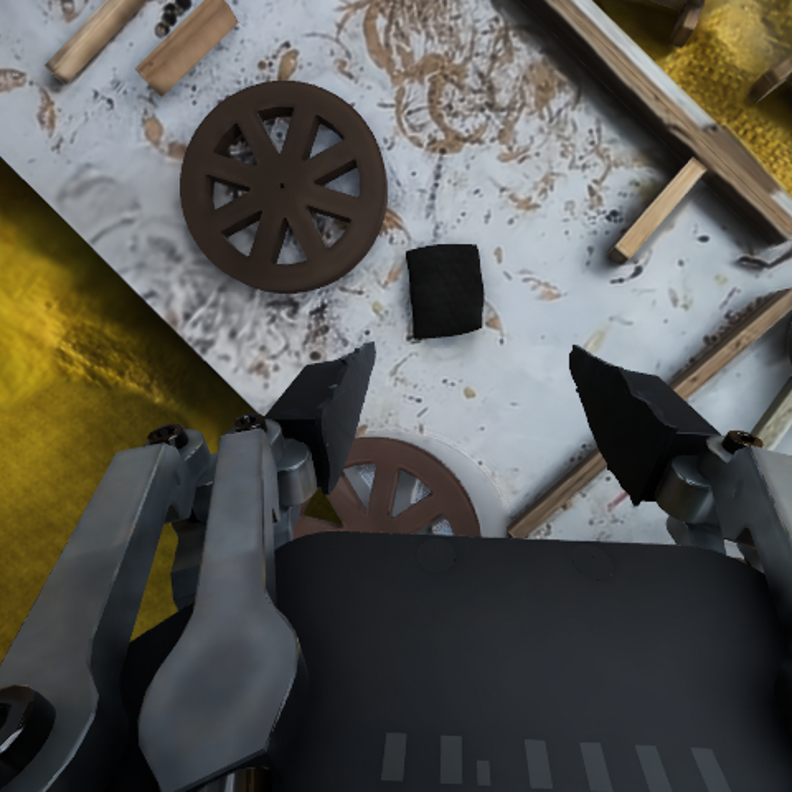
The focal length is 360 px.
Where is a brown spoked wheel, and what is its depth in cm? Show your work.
Location: (282, 200)
Edge pixels: (283, 81), (283, 293)
Span in the image = 293 - 81 = 212 px
Actual span ~ 13.1 cm
Depth = focal length * actual span / span in the image = 360 * 13.1 / 212 = 22.2 cm
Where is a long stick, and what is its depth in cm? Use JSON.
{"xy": [645, 101], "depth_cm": 21.5}
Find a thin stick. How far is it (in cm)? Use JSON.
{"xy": [764, 319], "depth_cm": 21.3}
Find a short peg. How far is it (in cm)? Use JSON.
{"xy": [642, 223], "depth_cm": 21.4}
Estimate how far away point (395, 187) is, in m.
0.228
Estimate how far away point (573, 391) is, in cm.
22.6
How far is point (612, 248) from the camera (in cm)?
21.9
